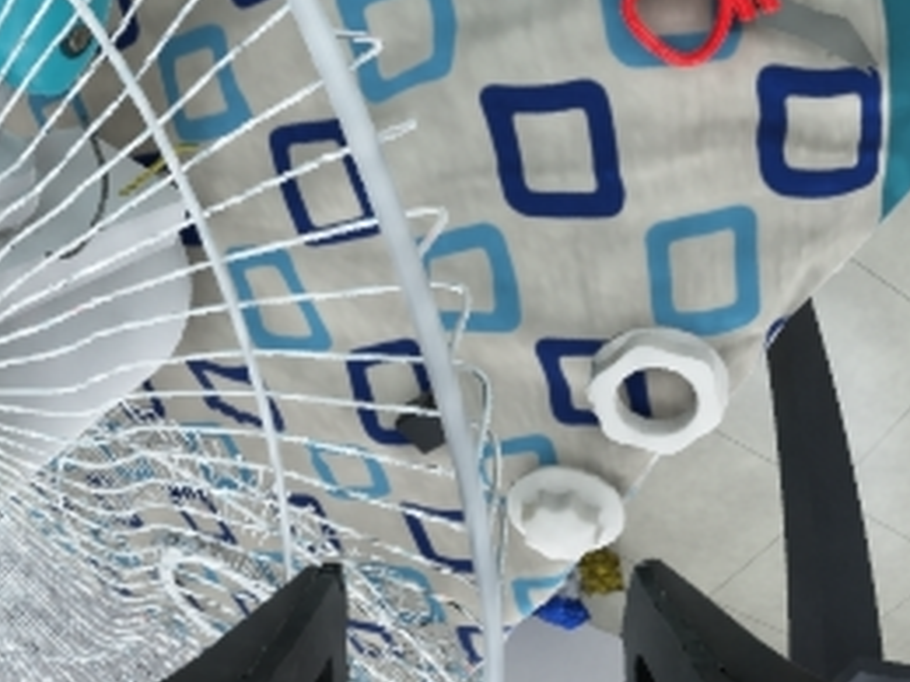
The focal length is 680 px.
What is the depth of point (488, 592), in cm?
8.2
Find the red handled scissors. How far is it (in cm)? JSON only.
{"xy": [845, 36], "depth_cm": 17.4}
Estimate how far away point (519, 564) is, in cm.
34.9
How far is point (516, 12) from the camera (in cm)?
20.6
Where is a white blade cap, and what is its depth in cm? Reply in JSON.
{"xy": [547, 494], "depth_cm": 30.1}
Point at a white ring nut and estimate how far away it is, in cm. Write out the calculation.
Pixel: (600, 379)
Opposite edges: (588, 389), (728, 389)
Span in pixels = 728 - 588 = 140 px
True span ≈ 5.5 cm
Distance = focal length × true span / span in pixels = 680 × 5.5 / 140 = 26.7 cm
